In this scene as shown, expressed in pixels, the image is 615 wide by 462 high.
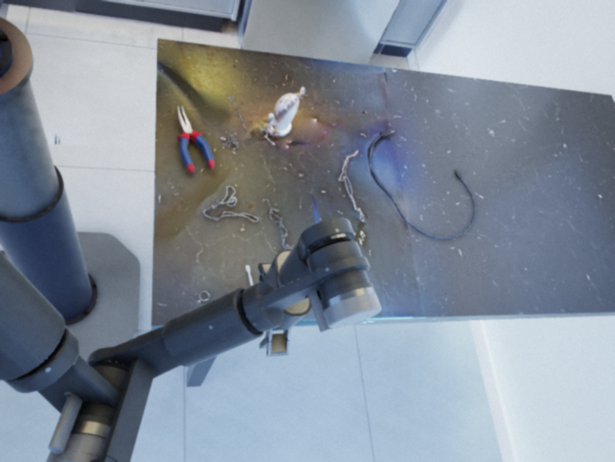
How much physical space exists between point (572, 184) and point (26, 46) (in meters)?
1.276

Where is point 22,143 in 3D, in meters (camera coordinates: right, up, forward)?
(-0.509, 0.157, 0.924)

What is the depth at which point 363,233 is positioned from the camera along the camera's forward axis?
1116mm

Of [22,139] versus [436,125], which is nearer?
[22,139]

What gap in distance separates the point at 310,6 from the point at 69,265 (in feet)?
4.773

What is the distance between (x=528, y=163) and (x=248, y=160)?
74.3cm

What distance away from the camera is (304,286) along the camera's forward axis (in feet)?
1.704

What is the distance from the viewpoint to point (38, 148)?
38.55 inches

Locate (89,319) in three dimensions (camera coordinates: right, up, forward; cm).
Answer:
(-75.0, -30.4, 177.6)

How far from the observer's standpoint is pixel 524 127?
1406 millimetres

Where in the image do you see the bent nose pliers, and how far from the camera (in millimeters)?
(205, 149), 1071 millimeters

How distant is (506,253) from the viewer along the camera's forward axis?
1.200 metres

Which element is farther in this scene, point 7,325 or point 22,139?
point 22,139

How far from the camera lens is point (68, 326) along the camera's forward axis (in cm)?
174.8

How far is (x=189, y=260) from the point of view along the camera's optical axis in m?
0.983

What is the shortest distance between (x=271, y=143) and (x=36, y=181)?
488mm

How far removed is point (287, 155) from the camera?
1.151 metres

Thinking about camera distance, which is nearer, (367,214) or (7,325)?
(7,325)

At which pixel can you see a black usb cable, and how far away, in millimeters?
(384, 133), 1241 millimeters
